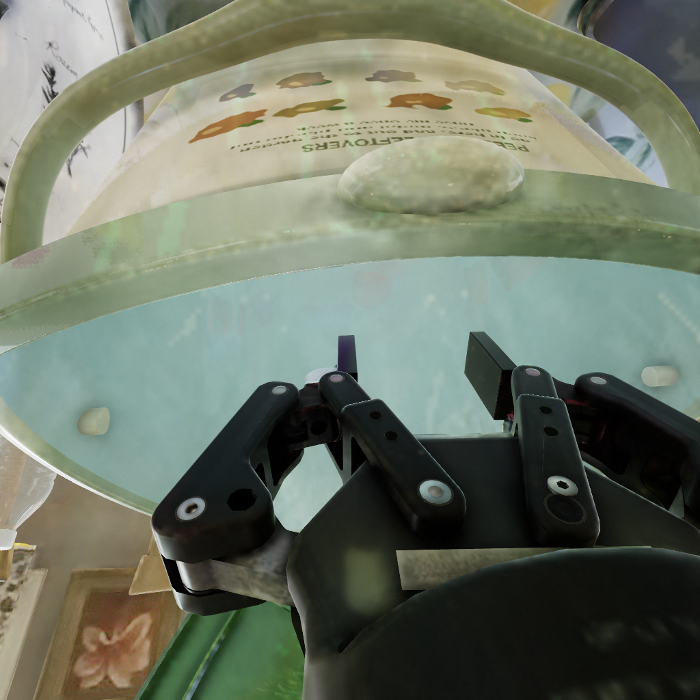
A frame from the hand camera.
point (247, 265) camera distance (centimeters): 7.9
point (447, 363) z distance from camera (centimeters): 26.1
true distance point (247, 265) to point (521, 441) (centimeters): 7.5
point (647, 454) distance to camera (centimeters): 10.2
